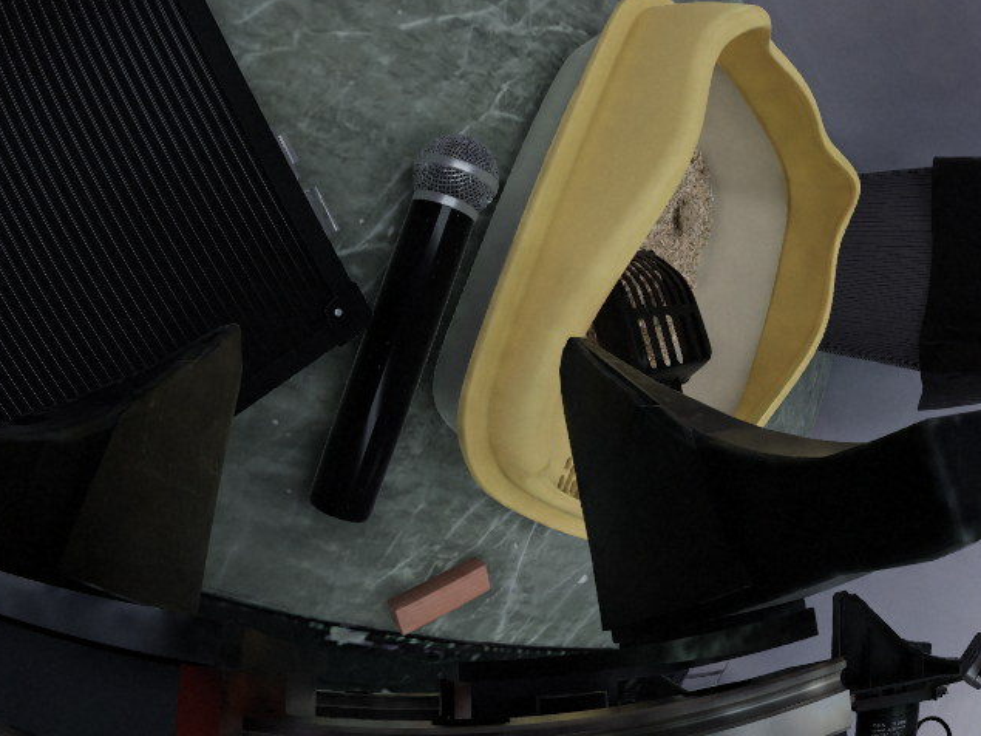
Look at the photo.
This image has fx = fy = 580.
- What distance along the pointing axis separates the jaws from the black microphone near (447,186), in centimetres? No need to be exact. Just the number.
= 16
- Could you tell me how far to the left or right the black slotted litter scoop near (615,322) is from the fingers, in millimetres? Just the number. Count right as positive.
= +133
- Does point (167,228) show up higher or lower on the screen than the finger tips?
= Higher
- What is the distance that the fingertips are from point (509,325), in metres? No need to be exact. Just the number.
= 0.15
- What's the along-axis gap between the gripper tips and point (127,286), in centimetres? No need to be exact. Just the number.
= 5
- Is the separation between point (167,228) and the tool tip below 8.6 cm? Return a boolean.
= False
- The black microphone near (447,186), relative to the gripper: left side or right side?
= right
